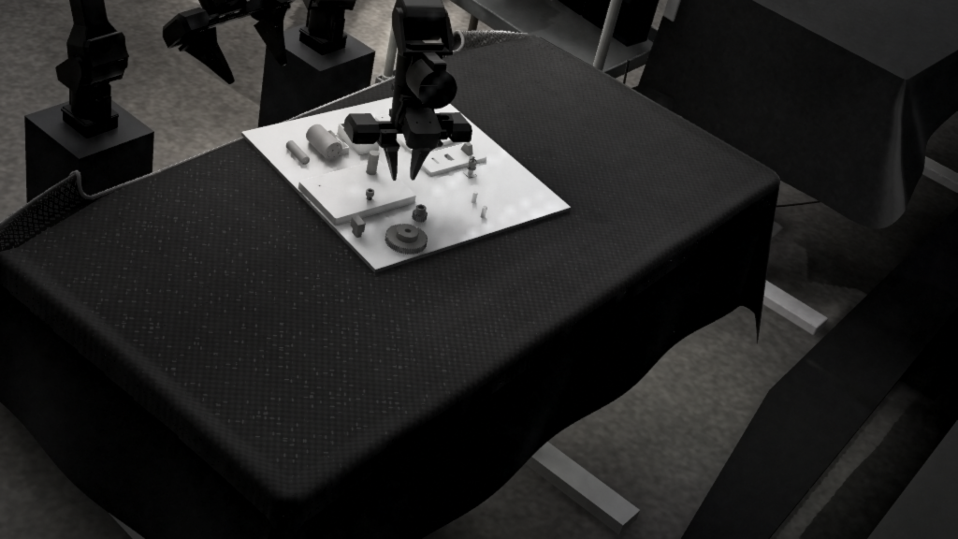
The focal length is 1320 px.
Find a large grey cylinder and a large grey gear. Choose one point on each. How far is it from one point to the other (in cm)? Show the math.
Large grey cylinder: pixel (335, 149), depth ≈ 209.5 cm
Large grey gear: pixel (416, 243), depth ≈ 195.7 cm
Offset across the image ≈ 20.4 cm
Depth offset = 209.5 − 195.7 = 13.8 cm
Straight-line distance = √(offset across the image² + depth offset²) = √(20.4² + 13.8²) = 24.6 cm
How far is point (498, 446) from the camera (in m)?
1.916
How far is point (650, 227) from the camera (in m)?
2.135
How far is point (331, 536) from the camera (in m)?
1.654
